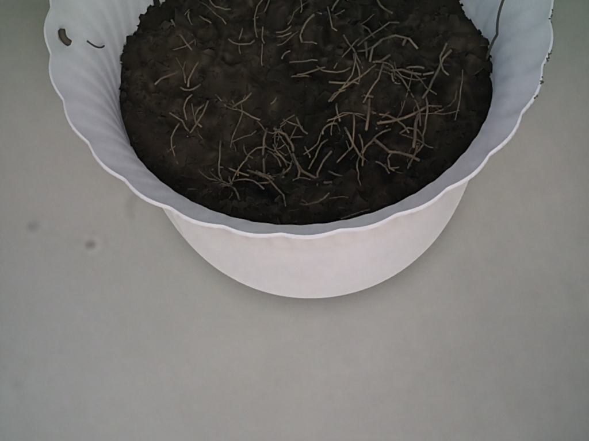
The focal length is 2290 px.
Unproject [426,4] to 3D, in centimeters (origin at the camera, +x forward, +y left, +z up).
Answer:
(59.3, -3.4, 5.6)

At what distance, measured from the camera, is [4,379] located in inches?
23.87

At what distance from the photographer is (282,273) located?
579 millimetres

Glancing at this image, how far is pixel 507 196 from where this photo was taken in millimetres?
624

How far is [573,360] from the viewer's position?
600 mm

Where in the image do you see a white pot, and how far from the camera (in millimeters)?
(301, 251), 562 millimeters

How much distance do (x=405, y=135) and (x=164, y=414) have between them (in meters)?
0.099

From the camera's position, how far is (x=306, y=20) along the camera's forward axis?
0.592 metres

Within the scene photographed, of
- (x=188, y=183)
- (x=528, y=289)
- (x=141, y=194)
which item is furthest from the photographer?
(x=528, y=289)

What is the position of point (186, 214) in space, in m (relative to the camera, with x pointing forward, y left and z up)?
(0.532, 0.025, 0.001)

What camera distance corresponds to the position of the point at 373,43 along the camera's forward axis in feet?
1.932

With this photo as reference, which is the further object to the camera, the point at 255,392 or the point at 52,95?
the point at 52,95

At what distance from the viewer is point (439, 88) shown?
1.896ft

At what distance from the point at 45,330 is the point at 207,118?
79 mm

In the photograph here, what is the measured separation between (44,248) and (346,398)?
9.4cm

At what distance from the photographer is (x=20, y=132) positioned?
0.642 m

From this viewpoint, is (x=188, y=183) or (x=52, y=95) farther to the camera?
(x=52, y=95)

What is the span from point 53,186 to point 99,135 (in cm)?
8.8
